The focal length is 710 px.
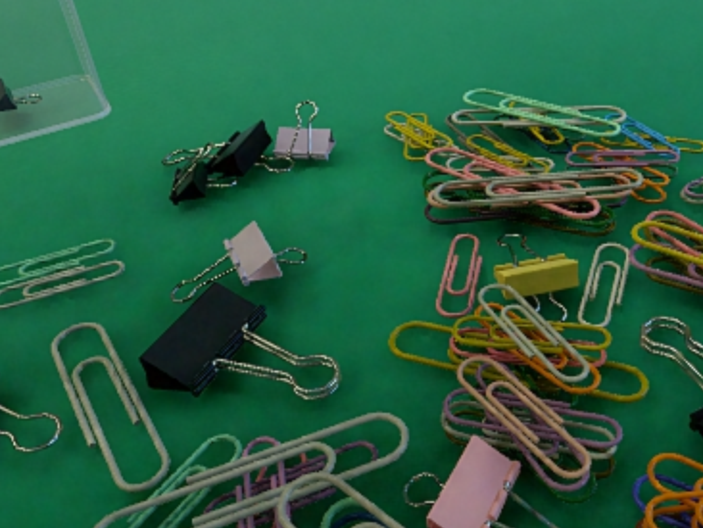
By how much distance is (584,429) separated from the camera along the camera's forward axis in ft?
0.358

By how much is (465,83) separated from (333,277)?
0.103 meters

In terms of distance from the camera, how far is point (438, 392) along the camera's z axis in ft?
0.412

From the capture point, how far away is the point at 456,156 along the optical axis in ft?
0.617

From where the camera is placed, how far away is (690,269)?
0.433ft

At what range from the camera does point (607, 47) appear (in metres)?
0.239

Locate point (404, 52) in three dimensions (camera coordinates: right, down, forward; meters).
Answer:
(0.020, -0.077, 0.254)

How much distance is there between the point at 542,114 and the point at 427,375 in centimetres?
9.8

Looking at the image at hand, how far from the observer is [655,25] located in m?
0.249

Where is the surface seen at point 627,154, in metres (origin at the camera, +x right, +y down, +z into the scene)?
(0.068, -0.027, 0.168)

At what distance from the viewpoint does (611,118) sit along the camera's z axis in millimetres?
197

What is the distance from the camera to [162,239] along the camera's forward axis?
0.176m

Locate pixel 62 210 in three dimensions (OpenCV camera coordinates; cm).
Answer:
(-7.3, -1.4, 19.3)

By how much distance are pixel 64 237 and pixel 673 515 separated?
0.486 ft

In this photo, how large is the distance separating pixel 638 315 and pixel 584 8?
18.2cm

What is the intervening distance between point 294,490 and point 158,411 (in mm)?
37

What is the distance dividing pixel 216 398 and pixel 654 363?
7.9cm

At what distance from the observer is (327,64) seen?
25.3cm
